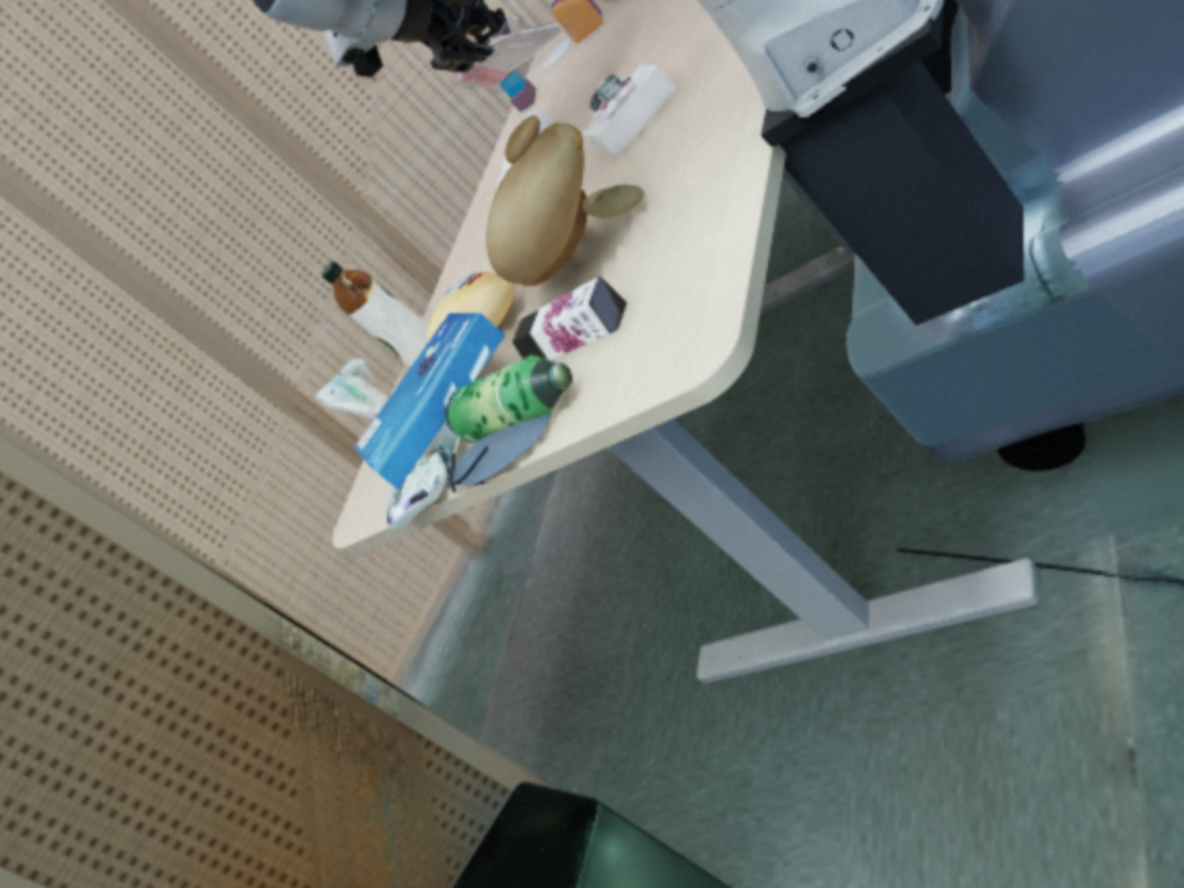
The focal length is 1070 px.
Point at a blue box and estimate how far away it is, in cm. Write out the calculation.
Location: (472, 349)
Endpoints: (374, 470), (482, 315)
Apparent span = √((482 − 374)² + (470 − 315)²) = 189 px
Actual span ≈ 23.6 cm
Depth = focal length × actual span / apparent span = 1070 × 23.6 / 189 = 133.6 cm
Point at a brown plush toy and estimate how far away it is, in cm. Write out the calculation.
Location: (542, 182)
Endpoints: (488, 254), (584, 157)
Apparent span = √((584 − 488)² + (254 − 157)²) = 136 px
Actual span ≈ 16.2 cm
Depth = focal length × actual span / apparent span = 1070 × 16.2 / 136 = 127.5 cm
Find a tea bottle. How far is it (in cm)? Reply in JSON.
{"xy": [390, 314], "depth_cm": 158.9}
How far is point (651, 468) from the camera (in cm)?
149.1
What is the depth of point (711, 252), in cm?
118.4
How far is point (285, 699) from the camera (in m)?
1.419
